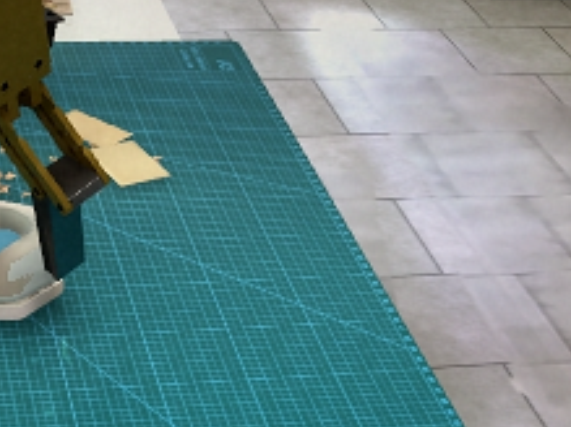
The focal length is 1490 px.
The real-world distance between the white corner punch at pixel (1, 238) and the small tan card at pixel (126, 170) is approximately 16 cm.
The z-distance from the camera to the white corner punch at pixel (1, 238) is 87 cm.
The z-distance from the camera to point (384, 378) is 84 cm.
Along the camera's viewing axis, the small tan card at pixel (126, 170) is 101 cm out.
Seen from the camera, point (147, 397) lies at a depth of 80 cm.
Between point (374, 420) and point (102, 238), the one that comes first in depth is point (374, 420).
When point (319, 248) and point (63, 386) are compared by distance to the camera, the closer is point (63, 386).
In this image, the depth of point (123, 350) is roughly 84 cm.
